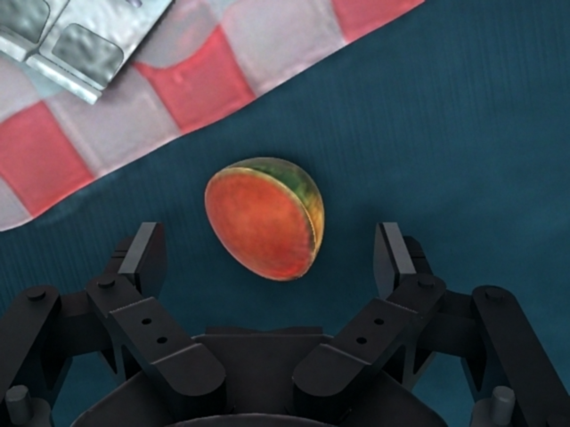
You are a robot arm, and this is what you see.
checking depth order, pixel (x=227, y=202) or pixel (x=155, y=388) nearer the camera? pixel (x=155, y=388)
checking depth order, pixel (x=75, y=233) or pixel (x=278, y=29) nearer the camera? pixel (x=278, y=29)
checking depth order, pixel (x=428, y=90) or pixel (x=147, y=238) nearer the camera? pixel (x=147, y=238)
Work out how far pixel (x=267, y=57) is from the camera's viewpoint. approx. 228 mm
